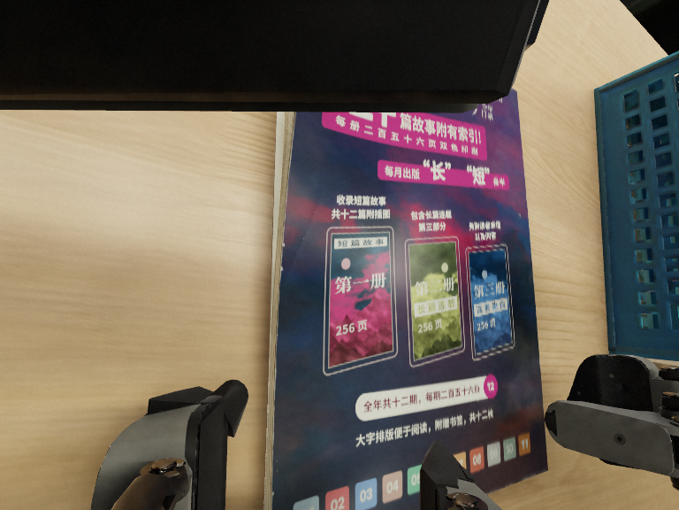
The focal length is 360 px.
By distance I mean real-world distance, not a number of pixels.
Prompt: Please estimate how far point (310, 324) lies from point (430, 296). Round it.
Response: 3 inches.

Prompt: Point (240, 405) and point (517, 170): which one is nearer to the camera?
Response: Point (240, 405).

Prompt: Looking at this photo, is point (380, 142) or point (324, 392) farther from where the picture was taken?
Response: Point (380, 142).

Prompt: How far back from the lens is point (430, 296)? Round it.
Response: 8 inches.

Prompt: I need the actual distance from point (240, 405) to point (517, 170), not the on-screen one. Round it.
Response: 9 inches.

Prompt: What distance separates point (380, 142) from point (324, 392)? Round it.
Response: 5 inches.

